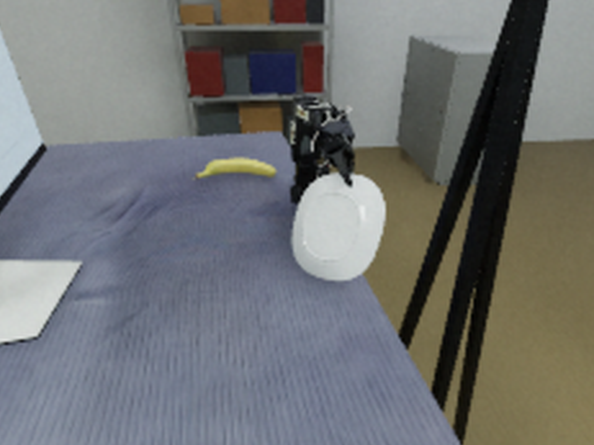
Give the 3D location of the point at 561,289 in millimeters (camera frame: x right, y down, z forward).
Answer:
(1303, 346, 1922)

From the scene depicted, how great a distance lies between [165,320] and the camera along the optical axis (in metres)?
0.699

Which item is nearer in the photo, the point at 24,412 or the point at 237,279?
the point at 24,412

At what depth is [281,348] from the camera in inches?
24.82

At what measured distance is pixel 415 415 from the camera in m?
0.511

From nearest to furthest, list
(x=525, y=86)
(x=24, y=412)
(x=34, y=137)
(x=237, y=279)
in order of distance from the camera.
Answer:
(x=24, y=412)
(x=525, y=86)
(x=237, y=279)
(x=34, y=137)

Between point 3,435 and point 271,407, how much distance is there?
33.9cm

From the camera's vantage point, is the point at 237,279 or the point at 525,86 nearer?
the point at 525,86

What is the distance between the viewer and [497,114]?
0.603m

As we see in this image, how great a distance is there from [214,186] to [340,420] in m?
0.827

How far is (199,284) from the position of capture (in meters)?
0.790

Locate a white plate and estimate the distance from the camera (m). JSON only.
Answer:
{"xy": [343, 227], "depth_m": 0.756}

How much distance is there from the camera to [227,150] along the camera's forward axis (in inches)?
58.01

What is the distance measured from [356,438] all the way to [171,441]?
0.234 m

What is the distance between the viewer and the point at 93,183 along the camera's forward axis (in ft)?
4.036

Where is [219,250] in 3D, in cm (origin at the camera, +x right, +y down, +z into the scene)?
(-15.9, 7.4, 89.7)

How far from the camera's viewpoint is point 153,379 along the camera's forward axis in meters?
0.582

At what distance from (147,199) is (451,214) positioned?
30.46 inches
